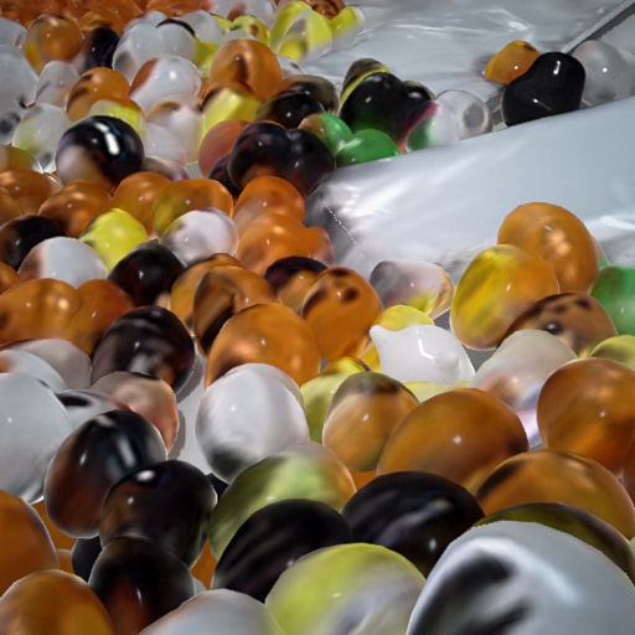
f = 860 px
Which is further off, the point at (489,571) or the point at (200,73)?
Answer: The point at (200,73) is further away.
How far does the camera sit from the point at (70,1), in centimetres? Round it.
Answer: Maybe 71 cm.
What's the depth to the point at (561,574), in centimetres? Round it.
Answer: Depth: 13 cm.
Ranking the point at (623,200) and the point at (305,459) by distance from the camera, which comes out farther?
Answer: Farther: the point at (623,200)
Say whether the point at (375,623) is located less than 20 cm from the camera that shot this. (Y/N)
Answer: Y
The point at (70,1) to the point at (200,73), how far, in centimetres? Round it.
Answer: Looks like 28 cm.
